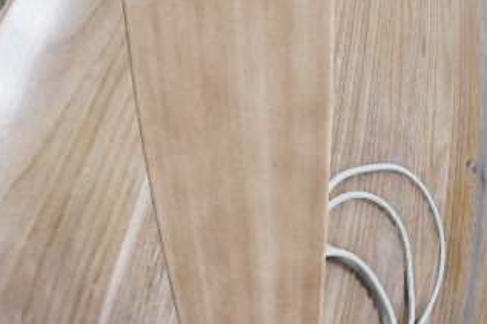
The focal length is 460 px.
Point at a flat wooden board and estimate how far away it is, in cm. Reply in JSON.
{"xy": [218, 171], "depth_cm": 9.5}
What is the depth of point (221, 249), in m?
0.10
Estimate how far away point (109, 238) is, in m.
0.22
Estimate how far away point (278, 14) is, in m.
0.08
